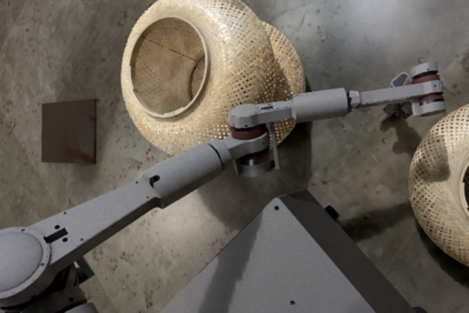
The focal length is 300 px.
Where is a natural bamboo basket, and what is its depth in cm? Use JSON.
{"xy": [212, 38], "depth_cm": 66.3}
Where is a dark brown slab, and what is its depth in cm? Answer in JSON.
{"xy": [65, 145], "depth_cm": 150.4}
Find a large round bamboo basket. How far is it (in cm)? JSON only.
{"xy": [451, 171], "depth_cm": 70.1}
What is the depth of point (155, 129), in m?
0.737
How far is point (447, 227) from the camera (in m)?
0.707
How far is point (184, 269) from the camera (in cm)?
122.7
